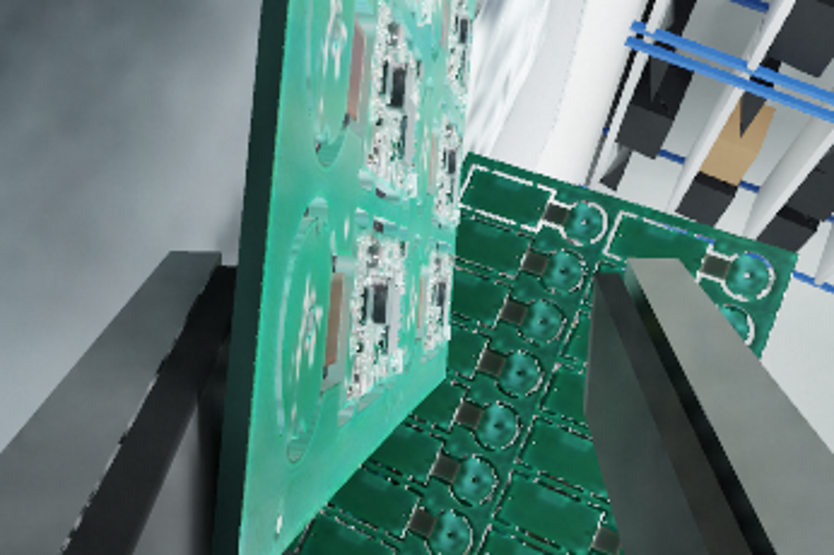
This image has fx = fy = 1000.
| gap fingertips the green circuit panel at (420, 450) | 30 cm |
